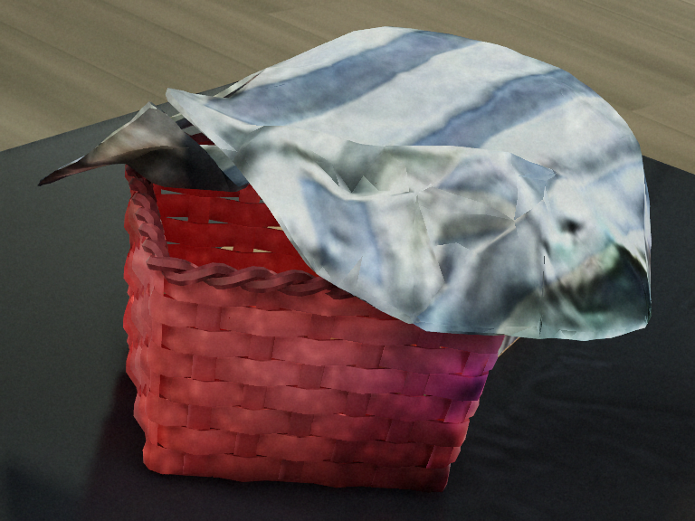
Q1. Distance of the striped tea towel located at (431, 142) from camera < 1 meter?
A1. Yes

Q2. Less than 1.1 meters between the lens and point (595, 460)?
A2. Yes

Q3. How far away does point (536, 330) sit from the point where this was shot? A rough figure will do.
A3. 0.70 meters

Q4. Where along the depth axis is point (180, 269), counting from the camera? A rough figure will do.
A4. 0.71 meters

